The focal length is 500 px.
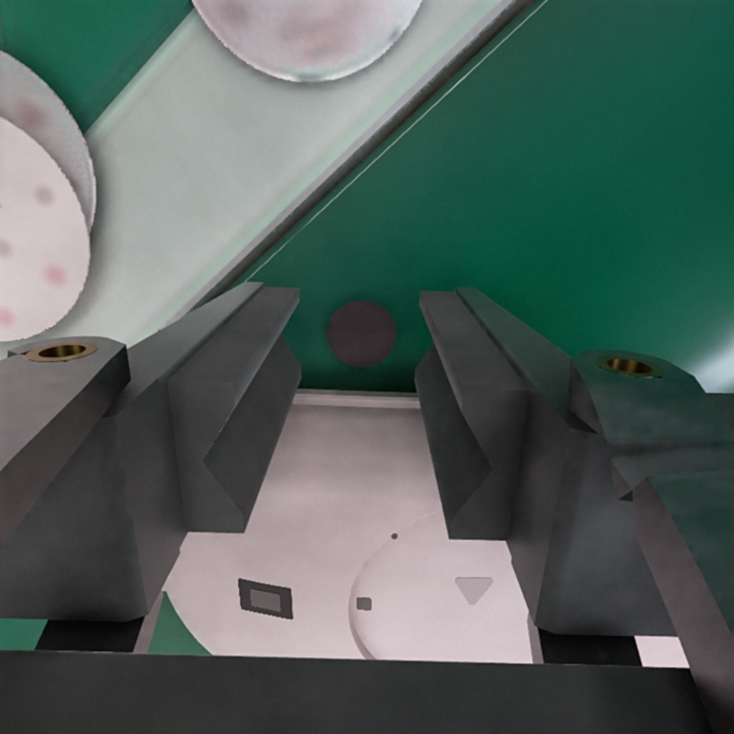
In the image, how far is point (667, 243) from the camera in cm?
12.1

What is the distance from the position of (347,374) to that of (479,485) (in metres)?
0.075

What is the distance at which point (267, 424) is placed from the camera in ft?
0.272

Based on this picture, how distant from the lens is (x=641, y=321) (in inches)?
5.03

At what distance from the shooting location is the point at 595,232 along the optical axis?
12.0cm

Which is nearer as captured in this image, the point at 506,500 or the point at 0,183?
the point at 506,500

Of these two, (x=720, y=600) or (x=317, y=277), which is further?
(x=317, y=277)

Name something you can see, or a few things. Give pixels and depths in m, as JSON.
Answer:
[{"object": "dark round sticker", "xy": [375, 333], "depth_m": 0.126}]

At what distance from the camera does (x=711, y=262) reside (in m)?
0.122

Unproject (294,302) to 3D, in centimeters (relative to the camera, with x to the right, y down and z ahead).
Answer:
(-1.5, -1.3, 10.3)

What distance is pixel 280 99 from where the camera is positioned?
10.7cm

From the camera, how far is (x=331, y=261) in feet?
0.401

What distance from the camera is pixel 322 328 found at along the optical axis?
128 millimetres

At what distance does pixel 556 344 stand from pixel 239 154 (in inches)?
3.54

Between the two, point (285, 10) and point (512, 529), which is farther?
point (285, 10)

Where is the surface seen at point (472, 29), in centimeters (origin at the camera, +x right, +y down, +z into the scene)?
(2.2, -6.9, 10.2)

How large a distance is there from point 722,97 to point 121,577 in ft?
0.472

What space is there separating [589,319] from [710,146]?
46 mm
